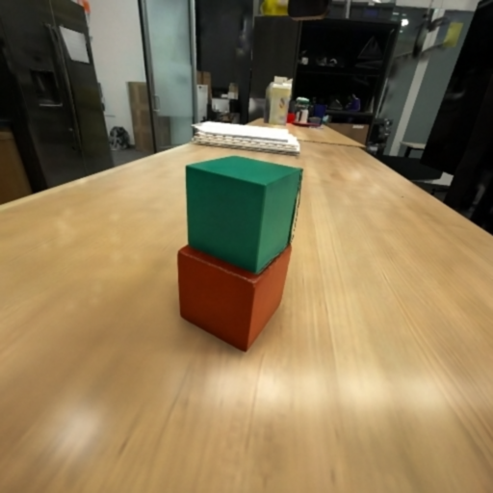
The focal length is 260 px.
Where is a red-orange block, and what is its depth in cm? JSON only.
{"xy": [213, 302], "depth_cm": 14.2}
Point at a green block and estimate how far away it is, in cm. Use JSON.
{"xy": [256, 216], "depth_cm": 11.3}
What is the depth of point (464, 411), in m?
0.127
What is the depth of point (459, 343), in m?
0.167
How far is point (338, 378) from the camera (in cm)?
13.7
